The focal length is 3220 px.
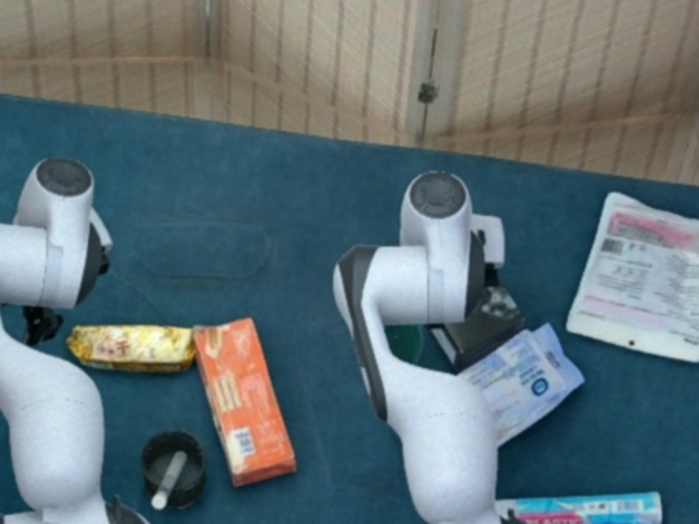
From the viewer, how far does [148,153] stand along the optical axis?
4688mm

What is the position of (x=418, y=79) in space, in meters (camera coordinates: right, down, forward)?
(0.099, -0.261, 4.607)

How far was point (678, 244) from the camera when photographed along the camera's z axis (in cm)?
463.2

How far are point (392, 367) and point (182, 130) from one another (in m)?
0.99

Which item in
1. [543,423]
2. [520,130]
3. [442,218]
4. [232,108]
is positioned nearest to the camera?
[442,218]

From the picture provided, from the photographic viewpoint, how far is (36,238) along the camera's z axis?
12.844 ft

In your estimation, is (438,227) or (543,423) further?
(543,423)

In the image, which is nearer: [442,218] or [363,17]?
[442,218]

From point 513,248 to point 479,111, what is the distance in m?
0.25

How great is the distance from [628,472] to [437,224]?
758 mm

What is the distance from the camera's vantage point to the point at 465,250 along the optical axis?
3.92 meters

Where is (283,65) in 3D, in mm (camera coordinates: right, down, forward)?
(-102, -303, 4962)

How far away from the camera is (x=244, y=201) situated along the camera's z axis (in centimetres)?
466.3

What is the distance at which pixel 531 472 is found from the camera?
177.66 inches

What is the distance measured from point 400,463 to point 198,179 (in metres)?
0.52

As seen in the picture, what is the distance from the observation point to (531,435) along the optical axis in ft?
14.88

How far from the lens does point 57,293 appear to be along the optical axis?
154.19 inches

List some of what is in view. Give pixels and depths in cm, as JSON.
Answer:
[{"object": "orange box", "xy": [233, 406], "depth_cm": 447.9}, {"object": "white flat pouch", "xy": [682, 272], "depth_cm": 461.4}, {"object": "yellow gold snack pack", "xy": [116, 353], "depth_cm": 452.4}, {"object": "pale blue wipes pack", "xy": [540, 366], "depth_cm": 449.6}, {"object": "clear white tube", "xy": [173, 470], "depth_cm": 440.9}]
